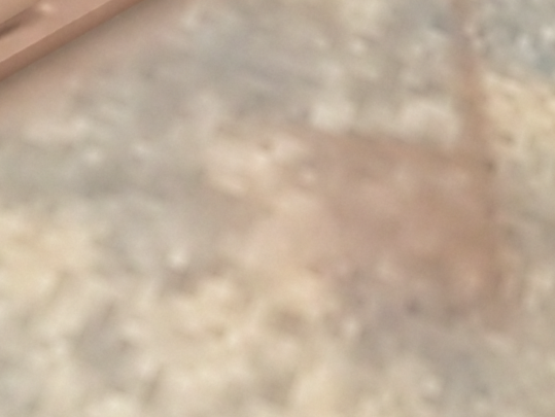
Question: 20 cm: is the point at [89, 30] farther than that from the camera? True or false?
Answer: True.

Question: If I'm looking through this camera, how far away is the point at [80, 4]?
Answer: 37.8 cm.

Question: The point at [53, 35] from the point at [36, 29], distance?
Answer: 0.5 cm.

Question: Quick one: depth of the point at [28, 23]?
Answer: 37.1 cm.

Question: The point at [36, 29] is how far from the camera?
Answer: 37.0 cm.

